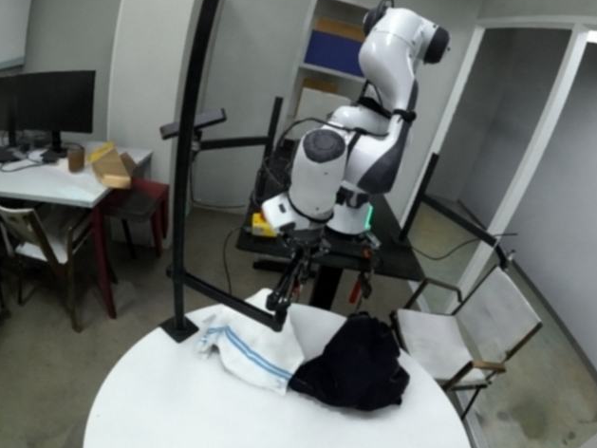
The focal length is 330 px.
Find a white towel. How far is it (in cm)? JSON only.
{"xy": [277, 354], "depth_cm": 77.9}
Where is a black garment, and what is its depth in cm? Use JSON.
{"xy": [354, 383], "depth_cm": 70.5}
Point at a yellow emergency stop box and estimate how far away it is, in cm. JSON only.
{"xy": [260, 232], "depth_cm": 93.5}
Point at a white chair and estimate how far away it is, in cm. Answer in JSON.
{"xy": [442, 345], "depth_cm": 148.9}
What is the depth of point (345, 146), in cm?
49.0
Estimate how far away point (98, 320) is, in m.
1.47
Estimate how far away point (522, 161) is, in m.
1.47
